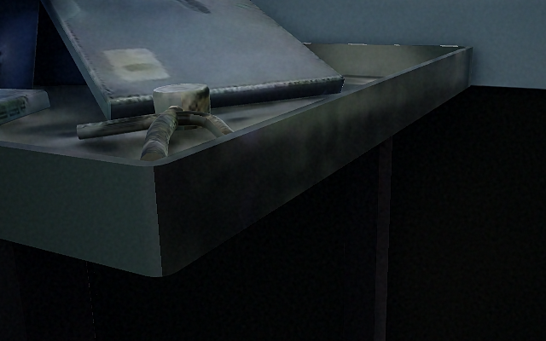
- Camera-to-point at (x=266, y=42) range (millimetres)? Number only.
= 457
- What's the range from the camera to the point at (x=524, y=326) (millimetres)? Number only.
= 543
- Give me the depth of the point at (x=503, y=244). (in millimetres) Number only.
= 534
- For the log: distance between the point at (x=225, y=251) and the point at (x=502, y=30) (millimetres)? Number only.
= 394
